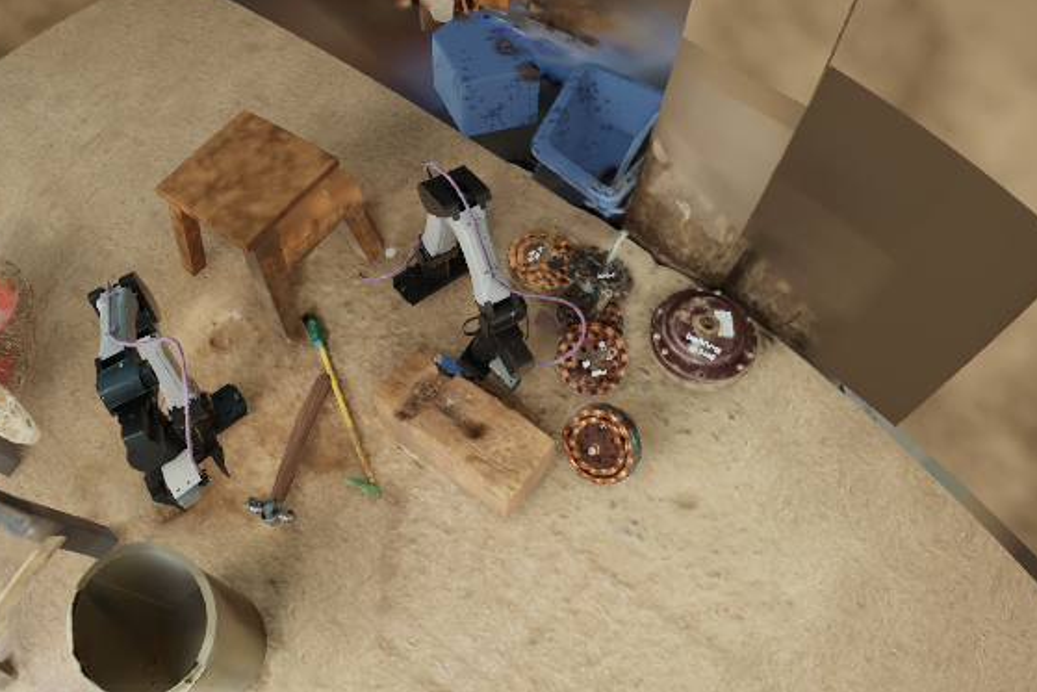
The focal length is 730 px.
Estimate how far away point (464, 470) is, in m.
1.390
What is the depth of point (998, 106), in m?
0.887
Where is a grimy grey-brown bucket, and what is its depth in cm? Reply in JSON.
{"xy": [128, 637], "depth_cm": 123.3}
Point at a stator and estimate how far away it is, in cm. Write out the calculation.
Pixel: (603, 461)
Edge pixels: (575, 412), (628, 475)
Apparent size = √((628 − 575)² + (475 − 412)²) = 82 px
Actual size ≈ 16.3 cm
Distance from the camera = focal length × actual size ÷ apparent size = 730 × 16.3 ÷ 82 = 145.1 cm
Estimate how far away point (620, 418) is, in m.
1.396
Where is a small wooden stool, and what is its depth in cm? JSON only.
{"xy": [240, 177], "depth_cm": 137.1}
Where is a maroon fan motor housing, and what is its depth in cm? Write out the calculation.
Pixel: (685, 340)
Edge pixels: (663, 300), (742, 379)
Apparent size = √((742 − 663)² + (379 − 300)²) = 112 px
Actual size ≈ 25.1 cm
Distance from the camera = focal length × actual size ÷ apparent size = 730 × 25.1 ÷ 112 = 163.6 cm
